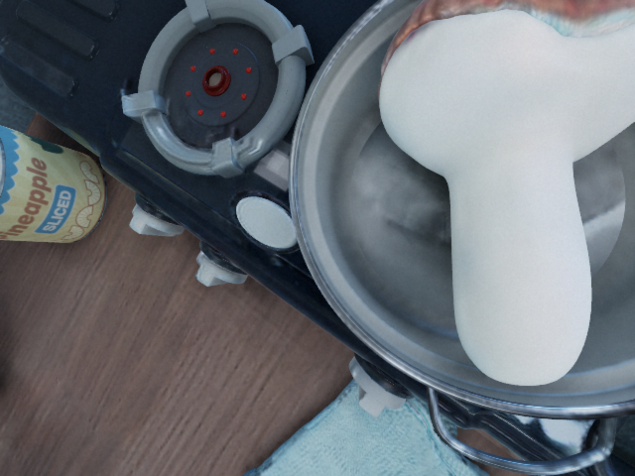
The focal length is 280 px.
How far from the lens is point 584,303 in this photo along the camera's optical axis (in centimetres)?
4.5

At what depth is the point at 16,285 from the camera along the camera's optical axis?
8.32 inches

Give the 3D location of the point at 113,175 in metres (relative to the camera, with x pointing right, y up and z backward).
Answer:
(-0.106, 0.033, -0.145)

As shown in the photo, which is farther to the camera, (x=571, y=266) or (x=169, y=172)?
(x=169, y=172)

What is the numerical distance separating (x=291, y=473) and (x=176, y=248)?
14.3cm

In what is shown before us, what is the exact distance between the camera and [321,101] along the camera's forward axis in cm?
7.2

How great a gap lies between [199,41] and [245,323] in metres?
0.146

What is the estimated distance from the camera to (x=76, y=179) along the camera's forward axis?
177 millimetres

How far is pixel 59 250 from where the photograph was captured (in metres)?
0.204

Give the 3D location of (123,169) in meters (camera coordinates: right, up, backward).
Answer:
(-0.096, 0.034, -0.139)

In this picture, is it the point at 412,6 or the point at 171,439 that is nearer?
the point at 412,6

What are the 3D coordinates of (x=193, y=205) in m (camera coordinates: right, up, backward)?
(-0.056, 0.015, -0.128)

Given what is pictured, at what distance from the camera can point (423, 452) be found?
13.1cm

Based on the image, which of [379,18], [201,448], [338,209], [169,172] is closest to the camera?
[379,18]

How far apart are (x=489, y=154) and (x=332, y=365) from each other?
132mm

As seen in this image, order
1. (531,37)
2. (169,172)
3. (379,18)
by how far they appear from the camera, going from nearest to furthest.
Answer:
(531,37), (379,18), (169,172)

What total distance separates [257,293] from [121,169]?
9.5cm

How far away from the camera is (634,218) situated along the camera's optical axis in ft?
0.251

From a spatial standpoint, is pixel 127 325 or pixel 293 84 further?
pixel 127 325

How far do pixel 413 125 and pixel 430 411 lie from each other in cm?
6.5

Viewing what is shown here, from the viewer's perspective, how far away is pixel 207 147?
0.401 feet

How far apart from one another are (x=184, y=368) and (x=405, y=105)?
0.614ft

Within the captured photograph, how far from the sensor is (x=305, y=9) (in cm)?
11.8
